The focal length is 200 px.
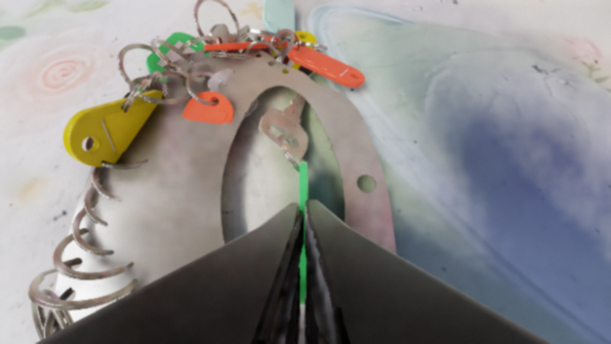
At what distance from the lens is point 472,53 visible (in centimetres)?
13.3

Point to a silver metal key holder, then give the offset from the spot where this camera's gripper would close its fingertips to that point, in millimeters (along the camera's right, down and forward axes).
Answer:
[161,205], offset (-54, -5, 4)

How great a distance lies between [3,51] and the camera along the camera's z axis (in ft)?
0.459

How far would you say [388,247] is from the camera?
81 millimetres

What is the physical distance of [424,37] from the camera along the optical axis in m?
0.141

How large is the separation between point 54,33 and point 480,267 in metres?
0.292

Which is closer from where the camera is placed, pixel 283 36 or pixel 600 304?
pixel 600 304

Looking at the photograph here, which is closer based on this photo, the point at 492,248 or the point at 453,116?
the point at 492,248

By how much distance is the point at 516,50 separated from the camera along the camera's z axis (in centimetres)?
13.4

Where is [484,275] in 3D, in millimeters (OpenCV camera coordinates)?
(69, 40, 79)

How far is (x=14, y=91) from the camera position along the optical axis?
0.405 feet

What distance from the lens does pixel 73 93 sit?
0.122m

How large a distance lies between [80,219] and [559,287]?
0.575 ft

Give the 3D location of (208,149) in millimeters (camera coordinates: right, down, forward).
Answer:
(-42, -10, 89)

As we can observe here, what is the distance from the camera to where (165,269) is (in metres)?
0.070

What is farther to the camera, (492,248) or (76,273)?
(492,248)

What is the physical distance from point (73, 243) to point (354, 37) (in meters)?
0.179

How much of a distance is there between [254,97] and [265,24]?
2.17 inches
